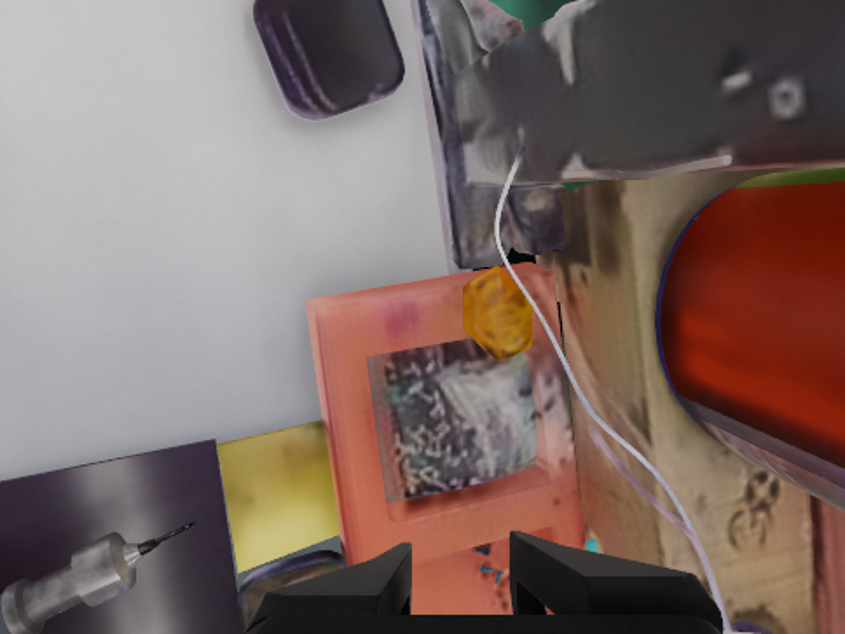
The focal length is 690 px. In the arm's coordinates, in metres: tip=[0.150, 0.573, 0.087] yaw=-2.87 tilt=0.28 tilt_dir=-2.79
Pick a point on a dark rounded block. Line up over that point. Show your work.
Dark rounded block: pixel (323, 48)
Where the gripper would land: (400, 468)
Offset right in the picture: about -0.025 m
Offset up in the picture: about 0.146 m
Picture right, in the arm's axes = (cos(yaw), sin(yaw)) = (cos(-2.87), sin(-2.87)) = (-0.963, -0.268)
Picture up, in the arm's axes = (-sin(yaw), cos(yaw)) = (0.268, -0.963)
Move = offset right * picture right + offset up * picture up = -0.025 * (-0.963, -0.268) + 0.146 * (0.268, -0.963) = (0.063, -0.134) m
New position = tip + move = (0.150, 0.573) + (0.063, -0.134) = (0.213, 0.439) m
Length of the move = sqrt(0.063^2 + (-0.134)^2) = 0.148 m
Lined up before moving (within 0.02 m)? 0.148 >= 0.02, so no
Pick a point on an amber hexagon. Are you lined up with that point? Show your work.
Amber hexagon: pixel (484, 317)
Where the gripper would land: (400, 468)
Offset right in the picture: about 0.027 m
Offset up in the picture: about 0.055 m
Picture right, in the arm's axes = (cos(yaw), sin(yaw)) = (cos(-2.87), sin(-2.87)) = (-0.963, -0.268)
Picture up, in the arm's axes = (-sin(yaw), cos(yaw)) = (0.268, -0.963)
Move = offset right * picture right + offset up * picture up = 0.027 * (-0.963, -0.268) + 0.055 * (0.268, -0.963) = (-0.011, -0.060) m
New position = tip + move = (0.150, 0.573) + (-0.011, -0.060) = (0.139, 0.513) m
Length of the move = sqrt((-0.011)^2 + (-0.060)^2) = 0.061 m
Lined up (within 0.02 m)? 0.061 >= 0.02, so no
